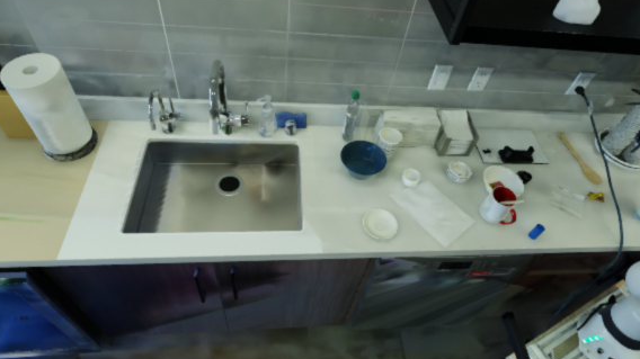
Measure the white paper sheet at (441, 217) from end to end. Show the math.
True size ≈ 24.6 cm
Opposite edges: (410, 188), (460, 235)
Apparent size = √((460 − 410)² + (235 − 188)²) = 69 px
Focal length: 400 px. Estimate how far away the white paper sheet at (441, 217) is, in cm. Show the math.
Distance = focal length × true size / apparent size = 400 × 24.6 / 69 = 142.6 cm
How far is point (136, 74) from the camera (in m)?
1.41
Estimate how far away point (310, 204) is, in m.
1.40
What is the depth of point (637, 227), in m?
1.51
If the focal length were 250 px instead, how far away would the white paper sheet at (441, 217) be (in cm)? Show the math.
Distance = focal length × true size / apparent size = 250 × 24.6 / 69 = 89.1 cm
